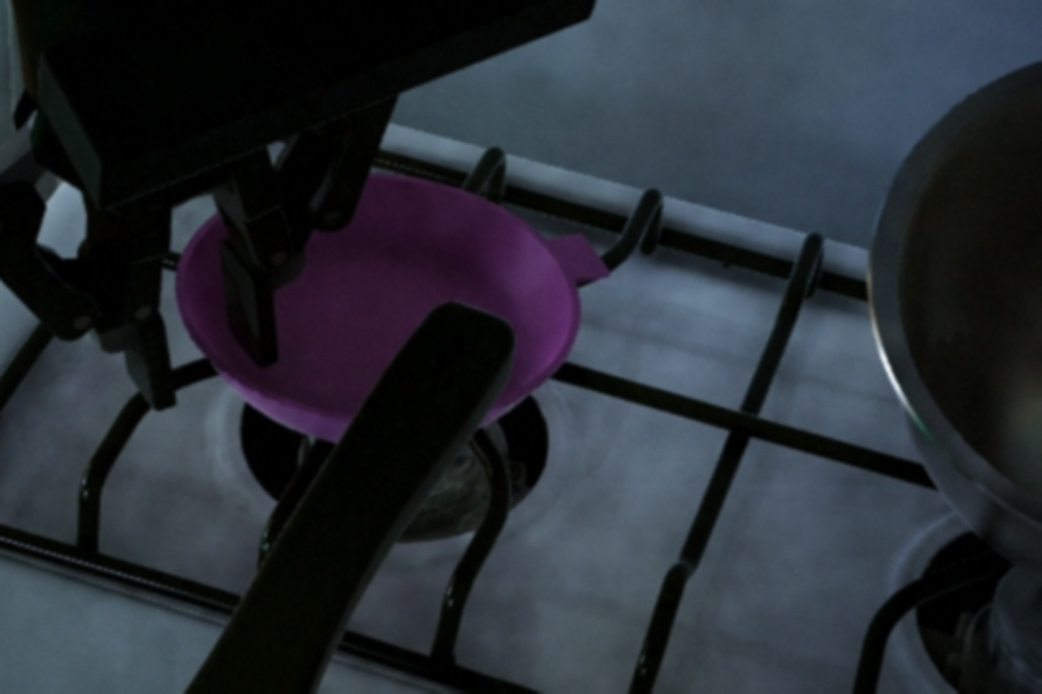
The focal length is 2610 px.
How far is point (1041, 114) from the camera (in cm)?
78.3
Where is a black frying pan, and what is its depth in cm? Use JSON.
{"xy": [379, 507], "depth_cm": 65.6}
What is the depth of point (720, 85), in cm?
100.1
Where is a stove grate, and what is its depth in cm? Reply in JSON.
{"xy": [809, 274], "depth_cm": 87.0}
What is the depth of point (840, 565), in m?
0.840
